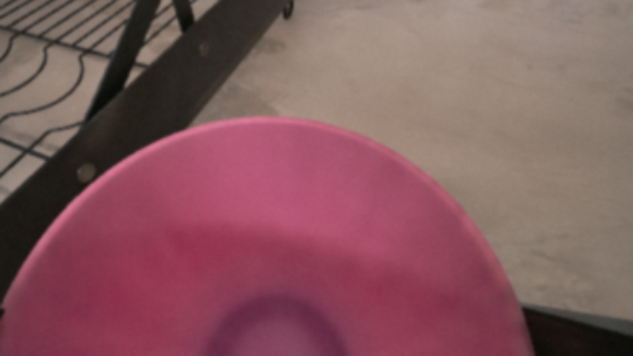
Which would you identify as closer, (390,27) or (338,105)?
(338,105)

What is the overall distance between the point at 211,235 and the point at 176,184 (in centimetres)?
2.9

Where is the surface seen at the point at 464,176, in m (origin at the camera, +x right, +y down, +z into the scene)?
(0.086, -0.002, 0.214)

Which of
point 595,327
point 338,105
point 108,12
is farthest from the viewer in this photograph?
point 108,12

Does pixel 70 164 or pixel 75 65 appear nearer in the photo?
pixel 70 164

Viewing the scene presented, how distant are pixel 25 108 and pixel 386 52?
28.6cm

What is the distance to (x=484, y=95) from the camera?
0.26m

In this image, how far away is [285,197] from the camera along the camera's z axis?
0.10 metres

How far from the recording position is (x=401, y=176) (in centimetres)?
7.1

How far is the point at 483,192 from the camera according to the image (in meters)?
0.21

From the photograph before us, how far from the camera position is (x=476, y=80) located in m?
0.27

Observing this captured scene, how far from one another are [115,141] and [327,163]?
11.0 centimetres

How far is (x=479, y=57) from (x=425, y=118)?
3.60 inches

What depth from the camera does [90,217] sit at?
0.06 metres

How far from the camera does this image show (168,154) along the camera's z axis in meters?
0.07

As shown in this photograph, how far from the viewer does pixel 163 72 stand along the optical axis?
15.4 cm

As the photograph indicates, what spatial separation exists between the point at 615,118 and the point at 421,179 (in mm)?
261

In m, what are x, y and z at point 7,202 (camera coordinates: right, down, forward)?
(-0.106, 0.008, 0.100)

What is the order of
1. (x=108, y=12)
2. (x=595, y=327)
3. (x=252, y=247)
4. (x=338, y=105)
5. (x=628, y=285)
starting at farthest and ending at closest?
(x=108, y=12)
(x=338, y=105)
(x=628, y=285)
(x=252, y=247)
(x=595, y=327)

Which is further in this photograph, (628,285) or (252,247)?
(628,285)

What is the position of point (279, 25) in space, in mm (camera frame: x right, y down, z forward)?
(-38, -141, 299)

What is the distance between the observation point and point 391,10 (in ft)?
1.06

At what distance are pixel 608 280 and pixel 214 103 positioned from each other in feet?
0.81
